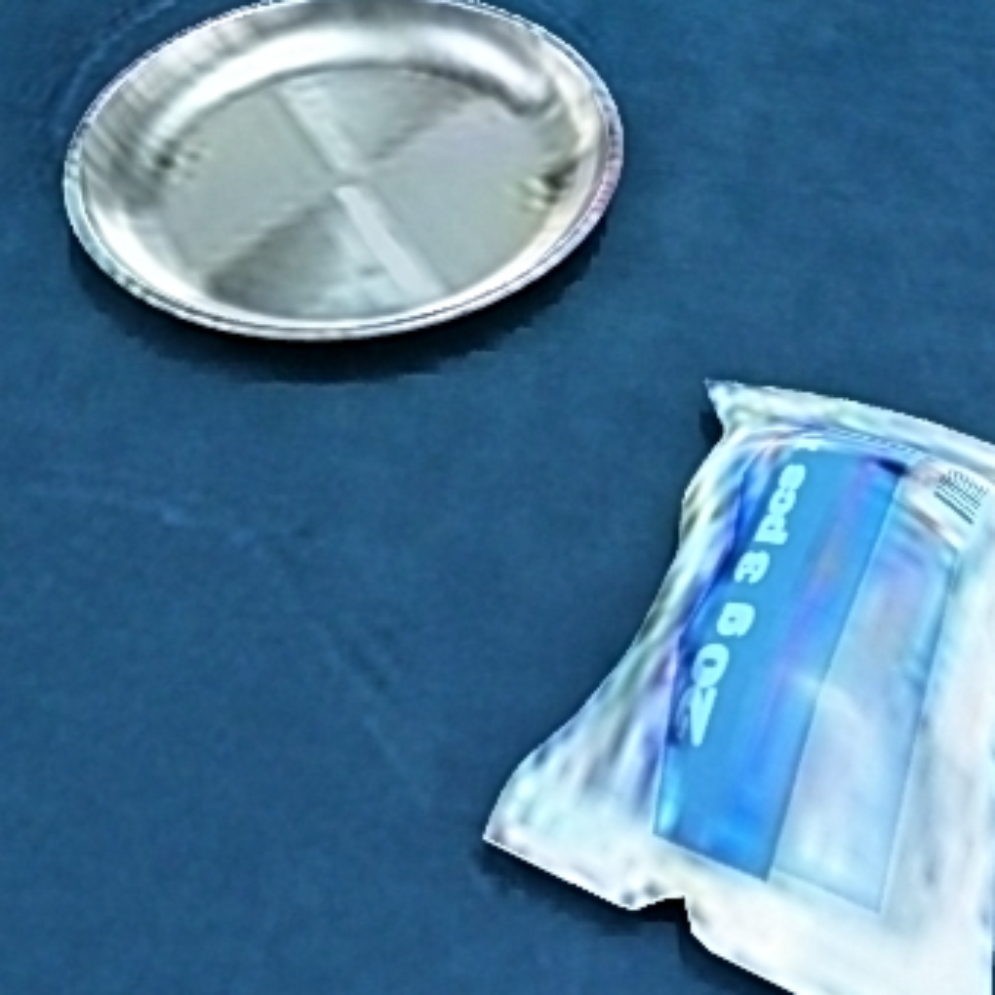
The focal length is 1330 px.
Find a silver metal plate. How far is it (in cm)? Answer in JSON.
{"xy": [238, 200], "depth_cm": 34.5}
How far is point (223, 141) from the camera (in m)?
0.36
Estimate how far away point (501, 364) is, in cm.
30.9
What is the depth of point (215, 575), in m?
0.27
